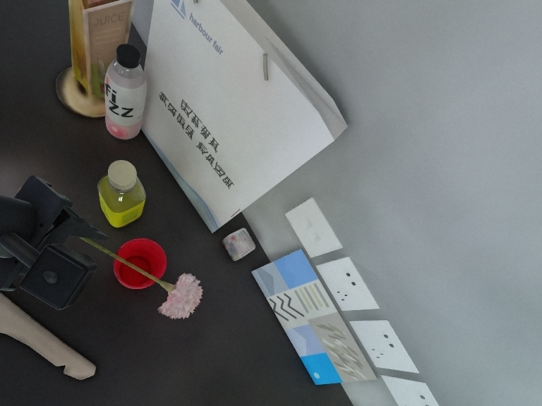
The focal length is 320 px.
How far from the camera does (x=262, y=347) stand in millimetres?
587

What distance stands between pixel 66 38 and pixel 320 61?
53.8 cm

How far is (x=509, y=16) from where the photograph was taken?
226 millimetres

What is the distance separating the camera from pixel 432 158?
309 millimetres

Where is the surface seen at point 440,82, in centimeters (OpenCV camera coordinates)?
(14.8, -10.6, 27.7)

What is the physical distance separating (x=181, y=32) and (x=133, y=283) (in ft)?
1.26

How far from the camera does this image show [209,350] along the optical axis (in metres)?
0.55

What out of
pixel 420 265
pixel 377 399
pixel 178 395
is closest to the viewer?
pixel 420 265

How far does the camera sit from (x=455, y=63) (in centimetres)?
26.3

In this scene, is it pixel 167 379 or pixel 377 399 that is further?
pixel 377 399

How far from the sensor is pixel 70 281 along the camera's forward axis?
0.869 ft

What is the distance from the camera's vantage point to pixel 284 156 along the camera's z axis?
0.39m

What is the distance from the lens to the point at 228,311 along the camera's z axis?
58.0cm

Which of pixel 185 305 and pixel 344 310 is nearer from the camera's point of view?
pixel 185 305

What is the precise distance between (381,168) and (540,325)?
0.21 m

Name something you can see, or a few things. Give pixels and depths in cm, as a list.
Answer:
- white paper bag [229,70]: 37.1 cm
- pink flower [190,297]: 45.0 cm
- beige wooden hanger [21,325]: 44.1 cm
- blue patterned panel [307,316]: 57.0 cm
- yellow drink bottle [129,204]: 45.6 cm

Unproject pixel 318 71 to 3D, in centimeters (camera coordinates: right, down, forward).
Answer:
(5.6, -15.4, 37.0)

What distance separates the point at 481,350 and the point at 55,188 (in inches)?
25.30
